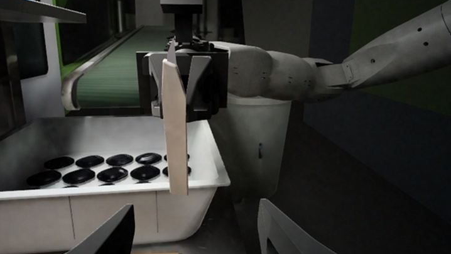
Camera frame vertical offset sign from the gripper's centerline for point (72,241): down
required lateral move for point (135,210): left
gripper line to point (171,232), vertical (wrist cam): down 25.2 cm
L/R of point (72,241) w.r.t. gripper: left
required lateral move for point (171,232): left
